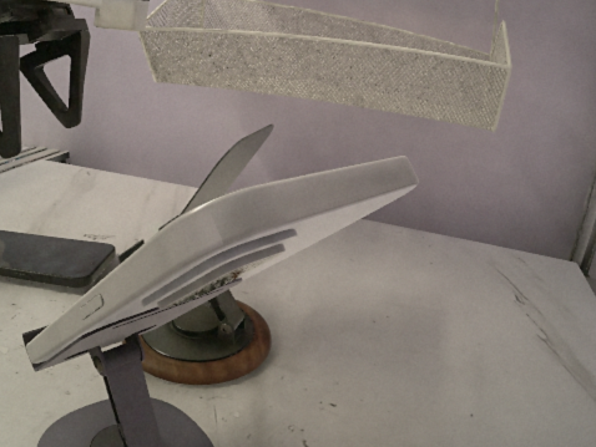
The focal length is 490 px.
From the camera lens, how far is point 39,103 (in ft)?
2.208

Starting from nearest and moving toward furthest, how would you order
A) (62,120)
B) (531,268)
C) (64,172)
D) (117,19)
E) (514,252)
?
(117,19) → (62,120) → (531,268) → (514,252) → (64,172)

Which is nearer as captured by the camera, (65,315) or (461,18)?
(65,315)

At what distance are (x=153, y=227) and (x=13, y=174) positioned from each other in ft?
0.841

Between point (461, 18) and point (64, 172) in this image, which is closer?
point (461, 18)

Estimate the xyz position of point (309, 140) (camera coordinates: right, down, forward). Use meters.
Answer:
(0.015, -0.098, 0.573)

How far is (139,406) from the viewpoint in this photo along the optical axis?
179 millimetres

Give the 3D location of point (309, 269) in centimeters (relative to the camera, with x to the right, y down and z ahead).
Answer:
(1.0, 3.8, 41.0)

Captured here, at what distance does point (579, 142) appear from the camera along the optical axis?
1.607ft

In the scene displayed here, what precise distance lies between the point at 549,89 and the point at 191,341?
1.468 ft

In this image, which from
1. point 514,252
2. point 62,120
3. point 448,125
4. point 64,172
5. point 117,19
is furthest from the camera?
point 64,172

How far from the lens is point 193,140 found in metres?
0.616

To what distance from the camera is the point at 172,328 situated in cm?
29.0

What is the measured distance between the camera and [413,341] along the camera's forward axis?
326 mm

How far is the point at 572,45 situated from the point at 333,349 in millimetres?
413

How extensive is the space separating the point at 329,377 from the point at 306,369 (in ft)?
0.051

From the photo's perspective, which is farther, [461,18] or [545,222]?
[545,222]

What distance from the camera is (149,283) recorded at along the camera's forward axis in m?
0.085

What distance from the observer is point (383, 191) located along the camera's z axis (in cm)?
10.3

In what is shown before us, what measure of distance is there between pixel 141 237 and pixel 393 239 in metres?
0.245

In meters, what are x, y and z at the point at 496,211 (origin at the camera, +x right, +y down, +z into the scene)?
(0.231, -0.013, 0.541)

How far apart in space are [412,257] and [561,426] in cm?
22.8

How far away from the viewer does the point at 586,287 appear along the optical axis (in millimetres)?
428
